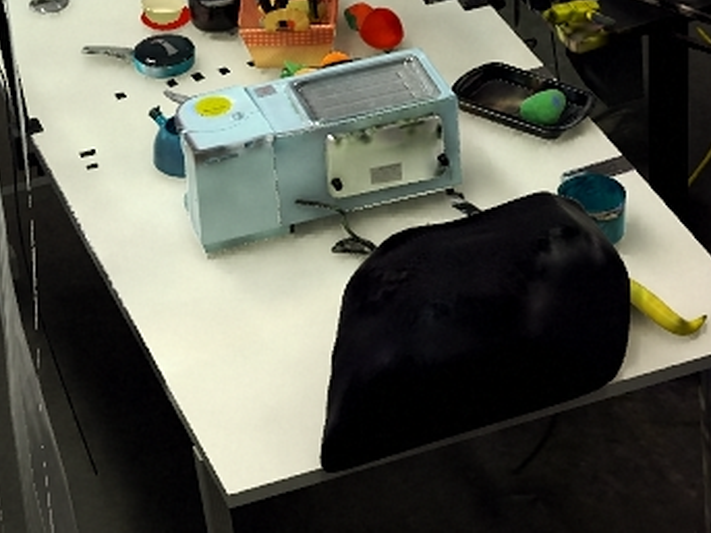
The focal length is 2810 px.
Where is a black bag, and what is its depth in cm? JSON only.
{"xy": [481, 355], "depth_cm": 413.6}
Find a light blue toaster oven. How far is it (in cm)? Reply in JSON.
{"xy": [299, 158], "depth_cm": 456.5}
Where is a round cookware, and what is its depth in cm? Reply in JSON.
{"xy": [158, 57], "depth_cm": 508.0}
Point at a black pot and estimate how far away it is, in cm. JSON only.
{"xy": [220, 13], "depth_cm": 516.8}
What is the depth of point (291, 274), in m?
4.561
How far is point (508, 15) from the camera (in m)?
6.718
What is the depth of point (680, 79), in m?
5.565
